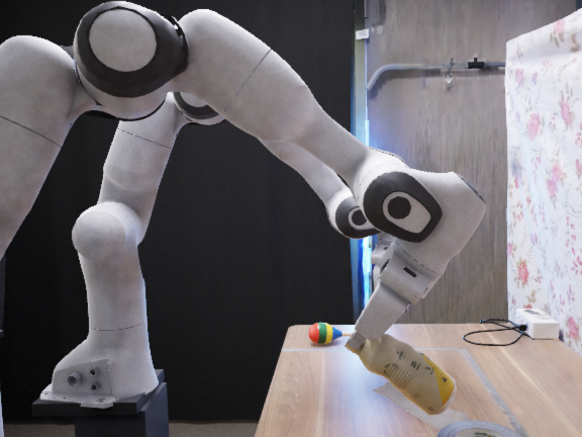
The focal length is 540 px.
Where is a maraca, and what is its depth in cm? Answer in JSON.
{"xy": [317, 331], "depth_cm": 141.0}
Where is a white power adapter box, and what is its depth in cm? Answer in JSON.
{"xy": [538, 329], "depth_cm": 143.6}
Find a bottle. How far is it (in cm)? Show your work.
Pixel: (417, 382)
Edges: (390, 383), (415, 349)
Size in pixels = √((415 − 390)² + (383 − 349)²) = 42 px
Physical size ≈ 6.6 cm
Depth = focal length × physical size ÷ size in pixels = 540 × 6.6 ÷ 42 = 84.9 cm
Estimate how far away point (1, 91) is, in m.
0.582
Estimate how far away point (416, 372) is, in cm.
81.2
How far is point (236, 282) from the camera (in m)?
2.759
